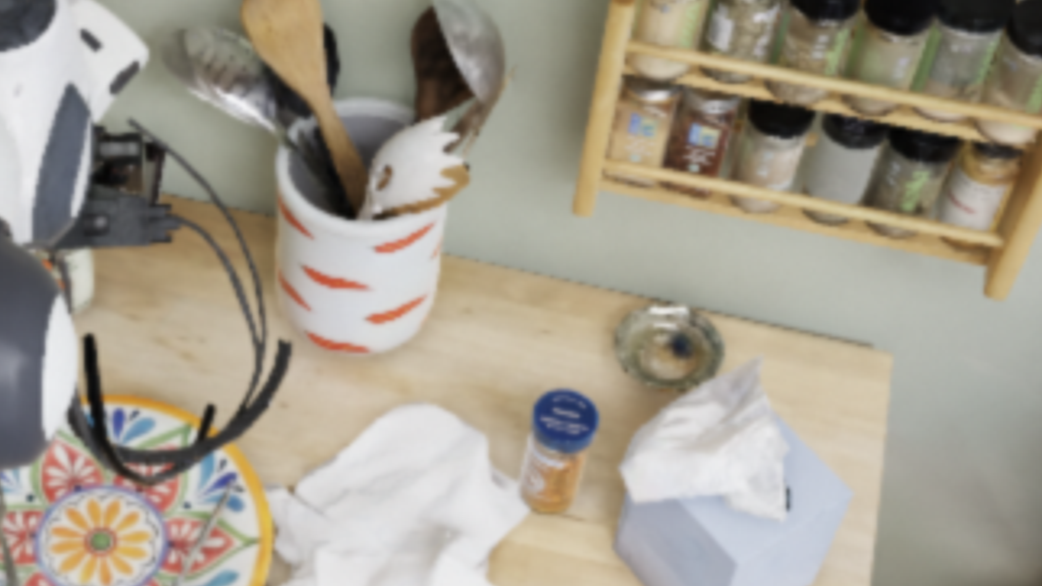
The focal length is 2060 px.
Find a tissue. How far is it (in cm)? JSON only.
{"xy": [671, 451], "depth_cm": 150.8}
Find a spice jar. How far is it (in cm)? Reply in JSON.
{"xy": [677, 11], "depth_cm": 141.9}
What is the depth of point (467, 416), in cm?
170.5
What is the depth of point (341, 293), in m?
1.67
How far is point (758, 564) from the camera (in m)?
1.49
